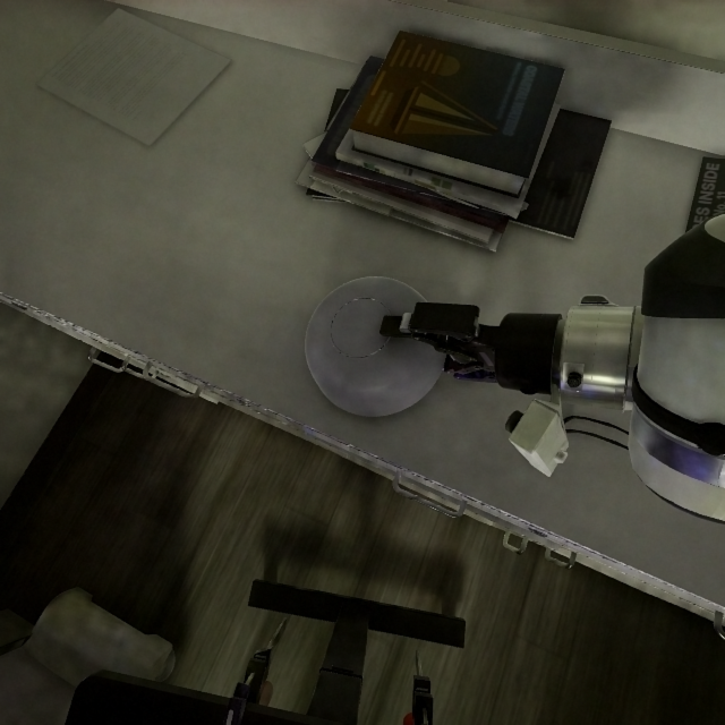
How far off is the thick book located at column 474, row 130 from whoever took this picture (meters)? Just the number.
0.510
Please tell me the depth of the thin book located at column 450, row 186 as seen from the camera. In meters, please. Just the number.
0.530
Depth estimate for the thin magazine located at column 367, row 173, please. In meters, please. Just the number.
0.554
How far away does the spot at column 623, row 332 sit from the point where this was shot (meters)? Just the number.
0.305
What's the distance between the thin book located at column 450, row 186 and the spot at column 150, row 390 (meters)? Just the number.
1.304
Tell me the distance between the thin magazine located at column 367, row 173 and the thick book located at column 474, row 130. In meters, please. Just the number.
0.147
